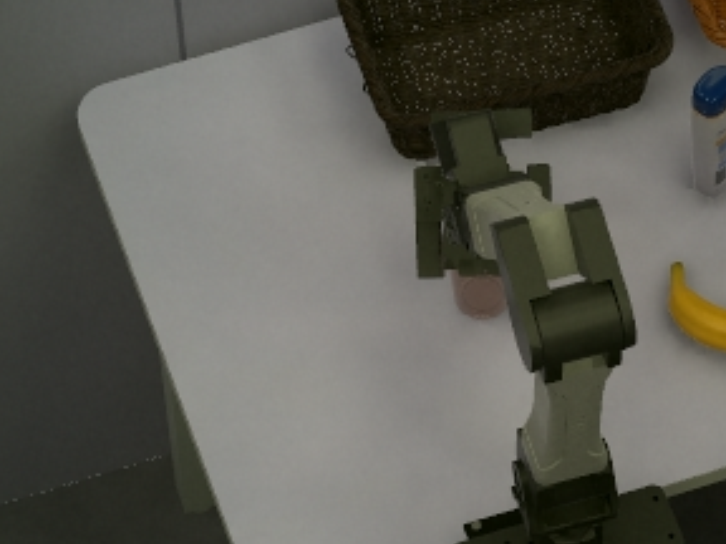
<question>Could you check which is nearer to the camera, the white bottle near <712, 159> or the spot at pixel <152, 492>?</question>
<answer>The white bottle near <712, 159>.</answer>
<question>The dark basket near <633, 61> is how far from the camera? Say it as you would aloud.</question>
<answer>Four hundred thirteen centimetres.</answer>
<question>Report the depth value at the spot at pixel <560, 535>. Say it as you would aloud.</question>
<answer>Three hundred eighty-two centimetres.</answer>
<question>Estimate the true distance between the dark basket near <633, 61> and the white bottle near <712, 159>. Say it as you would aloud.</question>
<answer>Twelve centimetres.</answer>
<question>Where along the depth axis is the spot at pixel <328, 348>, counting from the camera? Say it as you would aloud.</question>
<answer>Four hundred eight centimetres.</answer>
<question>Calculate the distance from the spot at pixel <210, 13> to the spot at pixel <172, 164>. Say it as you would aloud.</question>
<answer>Fifteen centimetres.</answer>
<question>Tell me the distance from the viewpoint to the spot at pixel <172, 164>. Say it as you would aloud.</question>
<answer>Four hundred twenty centimetres.</answer>
